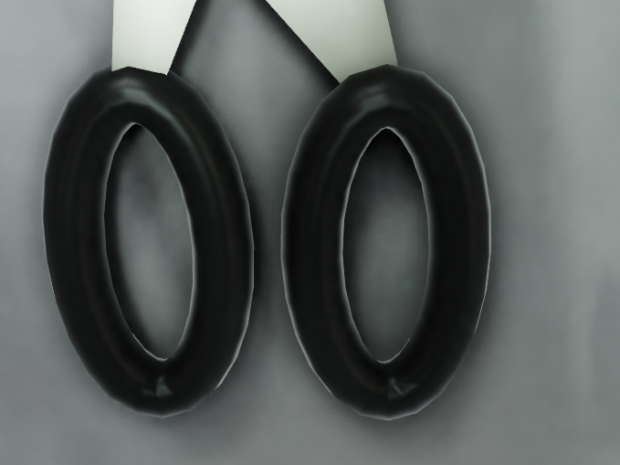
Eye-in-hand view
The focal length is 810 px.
Looking through the camera, the spot at (381, 89) is about 107 mm away.
Looking through the camera, the spot at (538, 206) is about 125 mm away.
Looking through the camera, the spot at (7, 186) is about 120 mm away.
Looking through the camera, the spot at (582, 237) is about 128 mm away.
Looking through the camera, the spot at (232, 95) is about 116 mm away.
